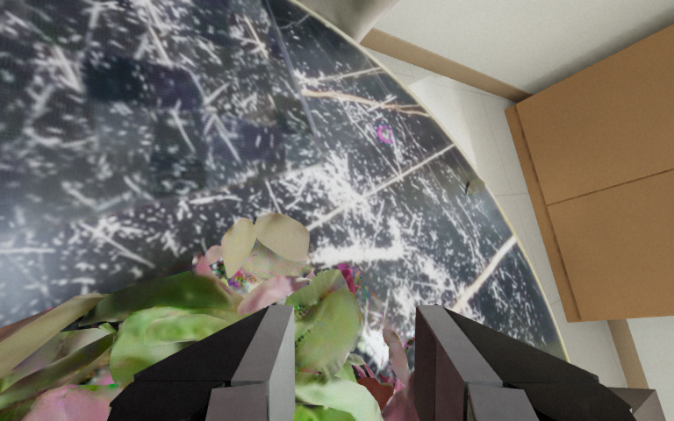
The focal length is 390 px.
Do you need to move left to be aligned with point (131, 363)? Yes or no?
Yes.

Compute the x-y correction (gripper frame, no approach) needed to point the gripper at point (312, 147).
Left 2.2 centimeters; up 6.6 centimeters.

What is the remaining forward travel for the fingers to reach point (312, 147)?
19.9 centimeters.

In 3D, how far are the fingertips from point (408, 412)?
9.2 centimeters.

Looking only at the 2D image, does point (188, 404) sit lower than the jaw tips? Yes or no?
Yes.

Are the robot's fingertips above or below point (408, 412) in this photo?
Above.

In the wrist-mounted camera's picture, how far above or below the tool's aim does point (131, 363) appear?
Down 1.8 centimeters.

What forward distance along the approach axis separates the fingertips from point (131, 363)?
3.3 centimeters.

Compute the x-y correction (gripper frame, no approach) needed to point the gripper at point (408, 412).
Right 2.6 centimeters; down 5.7 centimeters.

